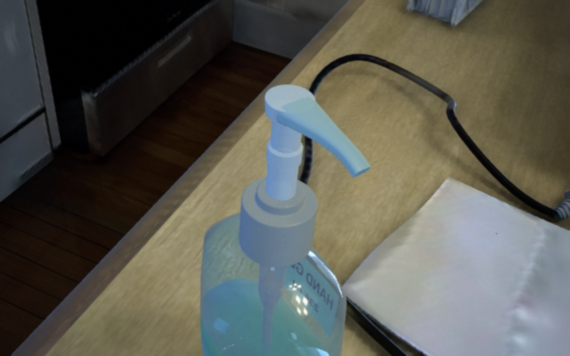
camera proximity the spot at pixel 557,169 vs the soap pump bottle at 264,300 = the soap pump bottle at 264,300
which farther the spot at pixel 391,202 vs the spot at pixel 24,40 = the spot at pixel 24,40
farther from lens, the spot at pixel 118,341 or the spot at pixel 198,238 = the spot at pixel 198,238
camera range to the spot at pixel 492,82 = 0.562 meters
camera depth of the spot at pixel 163,313 = 0.352 meters
